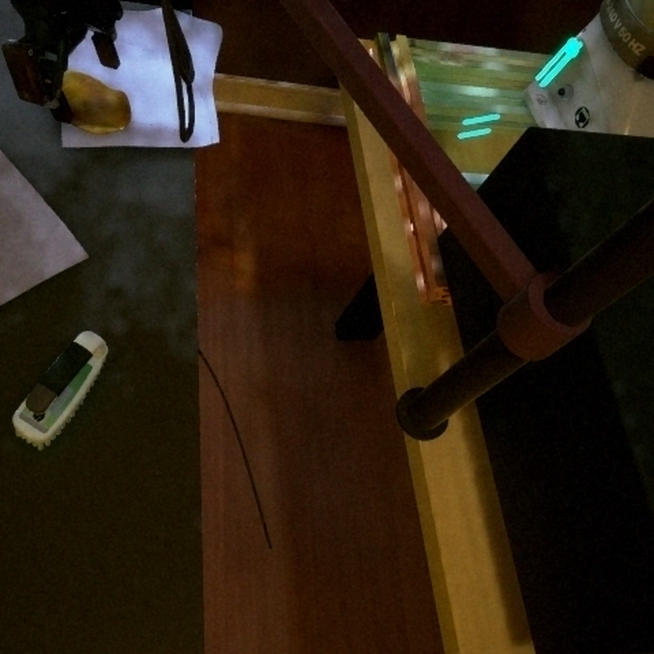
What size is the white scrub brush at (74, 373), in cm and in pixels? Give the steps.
Real size ≈ 10.5 cm
Edge pixels: (26, 439), (101, 338)
Size in pixels = sqrt((101 - 26)^2 + (439 - 338)^2) = 126 px
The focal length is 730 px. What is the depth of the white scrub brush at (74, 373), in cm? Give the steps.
Distance from the camera = focal length * real size / size in pixels = 730 * 10.5 / 126 = 60.8 cm
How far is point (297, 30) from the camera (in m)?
1.650
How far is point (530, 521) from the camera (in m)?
0.587
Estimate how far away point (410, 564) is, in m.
1.430
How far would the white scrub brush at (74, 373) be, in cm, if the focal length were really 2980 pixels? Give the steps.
Distance from the camera = focal length * real size / size in pixels = 2980 * 10.5 / 126 = 248.3 cm
